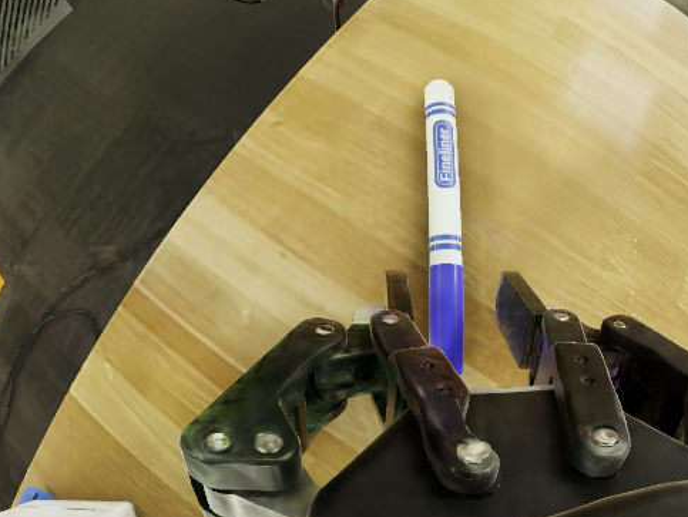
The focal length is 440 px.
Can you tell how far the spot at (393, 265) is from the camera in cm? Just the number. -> 19.0
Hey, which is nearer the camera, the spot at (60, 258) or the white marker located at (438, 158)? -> white marker located at (438, 158)
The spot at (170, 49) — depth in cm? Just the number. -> 114.4
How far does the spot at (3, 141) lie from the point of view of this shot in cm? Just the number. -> 111.3
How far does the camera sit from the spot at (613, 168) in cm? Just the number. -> 19.6
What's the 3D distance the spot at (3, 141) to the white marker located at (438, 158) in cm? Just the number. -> 153.2
